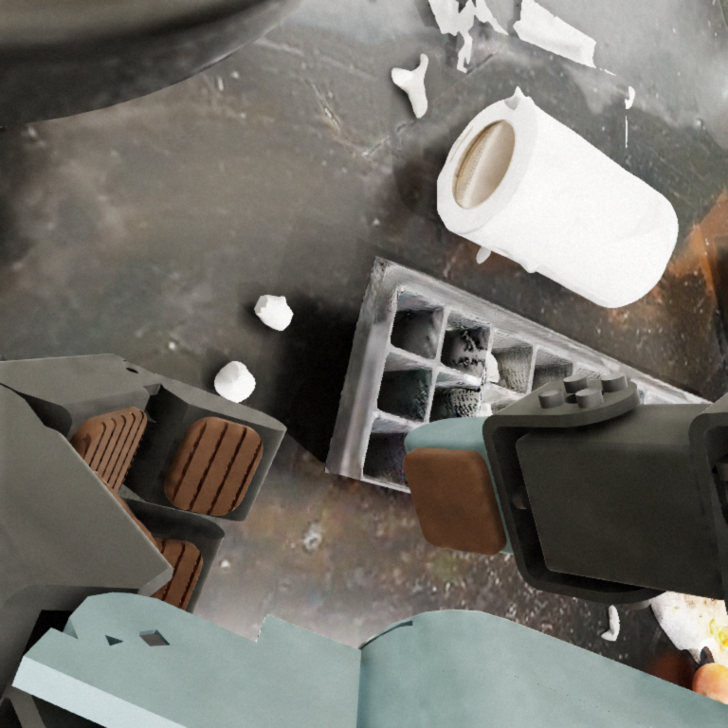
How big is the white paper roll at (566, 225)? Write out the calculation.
True span ≈ 11.9 cm
Edge pixels: (455, 142), (651, 289)
Span in pixels = √((651 − 455)² + (289 − 142)²) = 245 px
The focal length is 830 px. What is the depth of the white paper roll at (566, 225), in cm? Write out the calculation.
Distance from the camera = focal length × true span / span in pixels = 830 × 11.9 / 245 = 40.3 cm
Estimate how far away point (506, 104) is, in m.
0.37
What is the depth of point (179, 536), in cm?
15.6
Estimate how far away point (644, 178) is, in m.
0.50
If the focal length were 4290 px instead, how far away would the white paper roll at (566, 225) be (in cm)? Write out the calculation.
Distance from the camera = focal length × true span / span in pixels = 4290 × 11.9 / 245 = 208.4 cm
